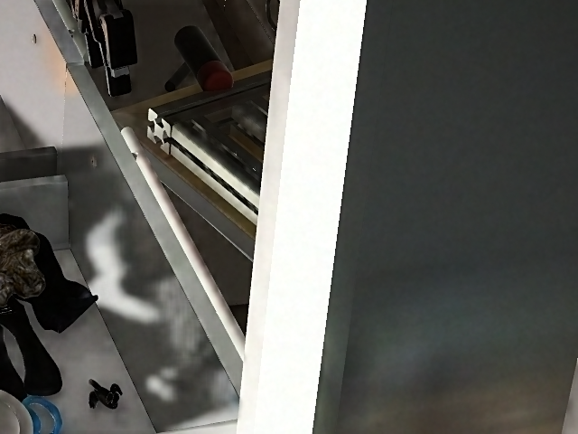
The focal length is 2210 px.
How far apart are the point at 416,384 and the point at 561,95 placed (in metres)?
0.201

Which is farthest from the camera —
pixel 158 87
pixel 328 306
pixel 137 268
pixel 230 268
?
pixel 158 87

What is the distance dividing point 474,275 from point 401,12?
19.3 cm

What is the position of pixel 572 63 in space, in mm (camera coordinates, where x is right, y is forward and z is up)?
(151, 1179, 82)

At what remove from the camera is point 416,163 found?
118.2 centimetres

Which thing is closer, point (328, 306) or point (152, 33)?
point (328, 306)

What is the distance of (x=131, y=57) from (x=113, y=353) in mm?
282

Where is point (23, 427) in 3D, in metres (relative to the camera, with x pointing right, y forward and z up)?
(-0.228, 1.897, -0.181)

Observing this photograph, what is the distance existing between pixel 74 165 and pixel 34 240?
3.71 inches

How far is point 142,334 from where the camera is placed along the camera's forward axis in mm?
2020

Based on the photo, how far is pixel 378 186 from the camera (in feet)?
3.878

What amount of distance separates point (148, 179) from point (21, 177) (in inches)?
8.50

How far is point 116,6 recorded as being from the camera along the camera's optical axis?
2.090 metres

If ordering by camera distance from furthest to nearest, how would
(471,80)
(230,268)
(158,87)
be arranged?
(158,87), (230,268), (471,80)

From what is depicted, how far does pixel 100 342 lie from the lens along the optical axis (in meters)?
2.112

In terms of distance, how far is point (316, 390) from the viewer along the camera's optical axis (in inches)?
51.23

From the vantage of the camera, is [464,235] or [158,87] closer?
[464,235]

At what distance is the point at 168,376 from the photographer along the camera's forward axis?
195.8 centimetres

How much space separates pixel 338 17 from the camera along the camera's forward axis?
114.7 centimetres

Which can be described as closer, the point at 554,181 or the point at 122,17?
the point at 554,181

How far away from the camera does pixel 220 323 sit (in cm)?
185.4

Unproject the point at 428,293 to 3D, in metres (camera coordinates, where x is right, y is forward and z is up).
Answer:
(0.079, 1.242, -0.043)

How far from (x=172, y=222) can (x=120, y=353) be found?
152 mm
